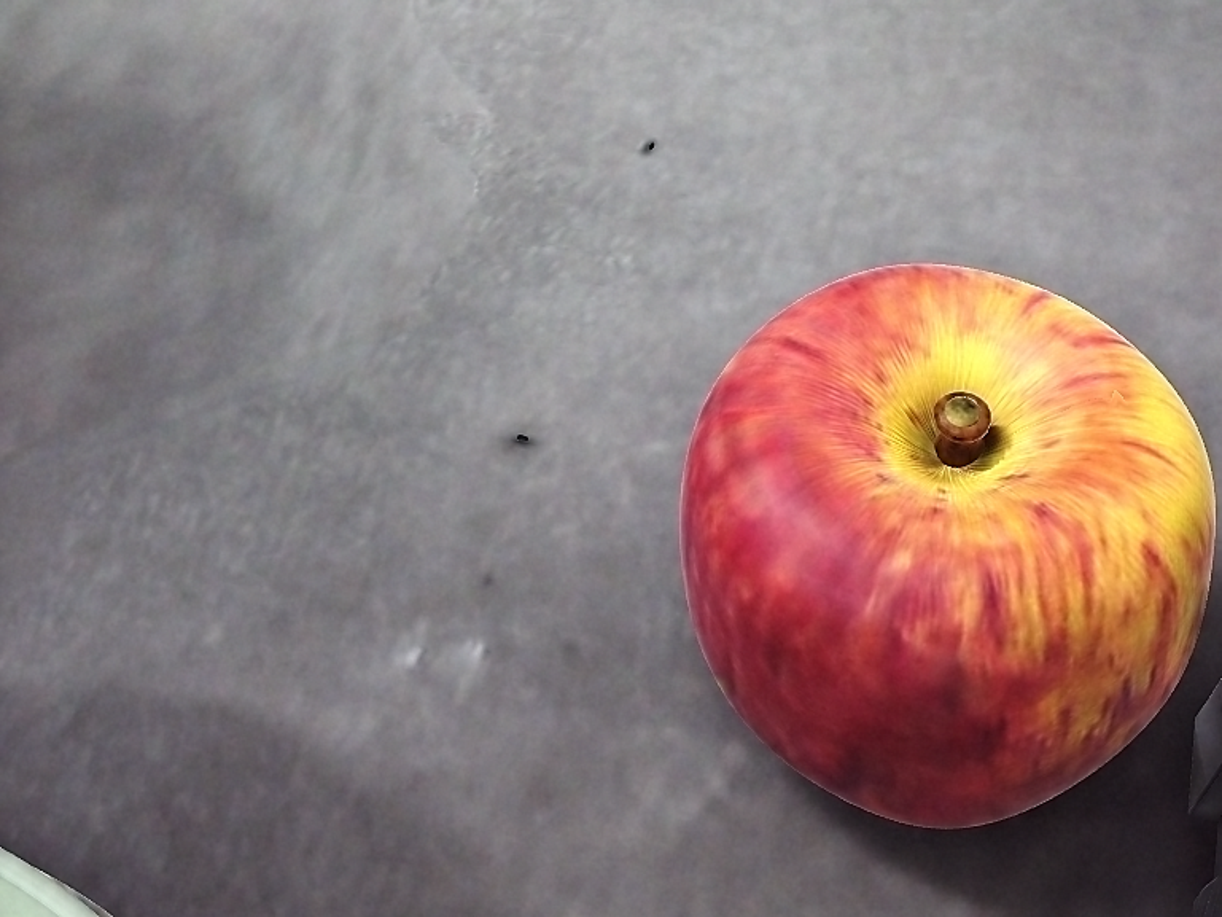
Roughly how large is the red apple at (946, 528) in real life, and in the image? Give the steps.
Real size ≈ 7.2 cm
Edges: (855, 805), (1028, 283)
Size in pixels = √((1028 − 855)² + (805 − 283)²) = 550 px
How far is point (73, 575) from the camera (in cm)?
26.5
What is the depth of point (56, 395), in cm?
28.6
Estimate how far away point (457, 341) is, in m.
0.28
